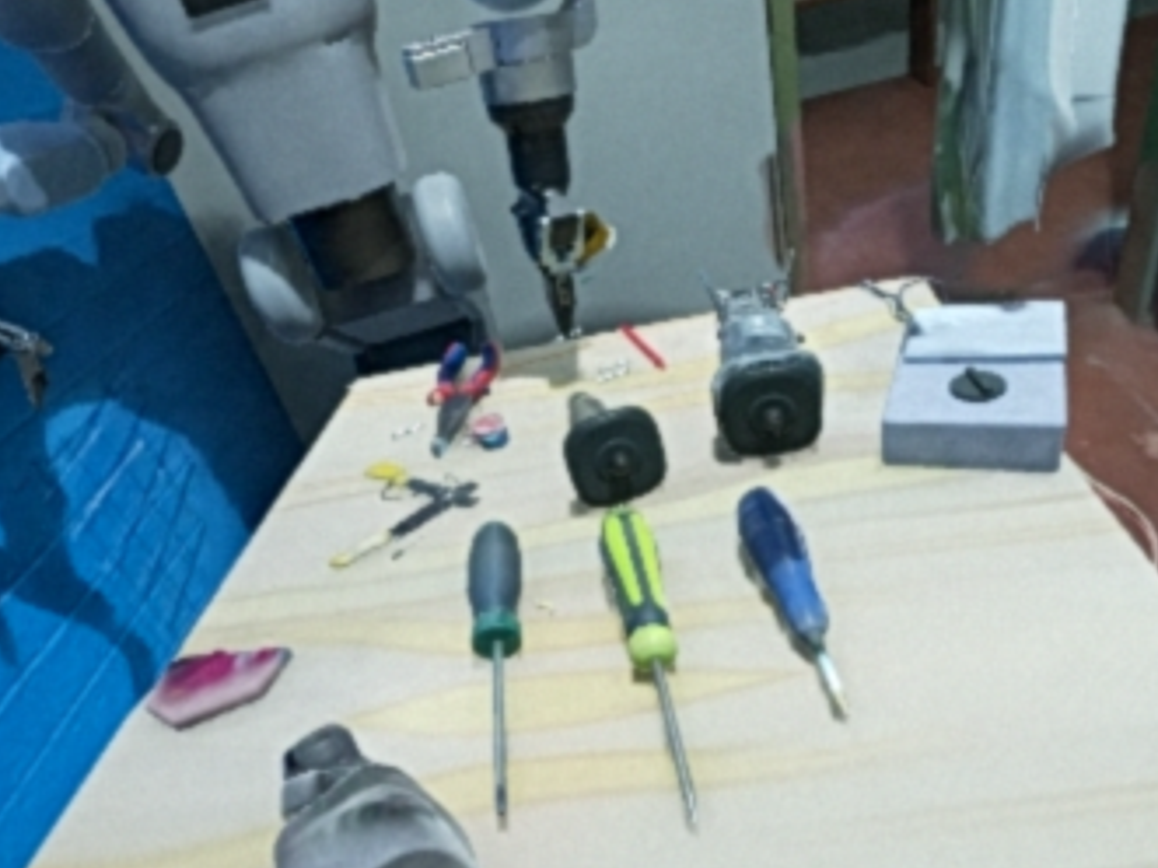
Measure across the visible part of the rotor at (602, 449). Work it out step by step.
True size: about 7.2 cm
Opposite edges: (564, 449), (663, 449)
Size in pixels = 663 - 564 = 99 px
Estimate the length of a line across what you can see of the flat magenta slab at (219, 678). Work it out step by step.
True size: about 9.7 cm
Opposite edges: (143, 709), (289, 650)
Size in pixels = sqrt((289 - 143)^2 + (709 - 650)^2) = 157 px
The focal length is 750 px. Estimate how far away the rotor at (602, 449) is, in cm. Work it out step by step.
Distance = focal length * true size / size in pixels = 750 * 7.2 / 99 = 54.5 cm
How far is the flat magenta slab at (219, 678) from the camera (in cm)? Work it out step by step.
Distance = focal length * true size / size in pixels = 750 * 9.7 / 157 = 46.3 cm
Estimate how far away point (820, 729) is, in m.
0.37
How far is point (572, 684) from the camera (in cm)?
42.9
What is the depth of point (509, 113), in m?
0.57
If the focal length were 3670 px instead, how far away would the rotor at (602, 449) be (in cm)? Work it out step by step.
Distance = focal length * true size / size in pixels = 3670 * 7.2 / 99 = 266.9 cm
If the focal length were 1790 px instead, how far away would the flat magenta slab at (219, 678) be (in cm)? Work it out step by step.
Distance = focal length * true size / size in pixels = 1790 * 9.7 / 157 = 110.6 cm
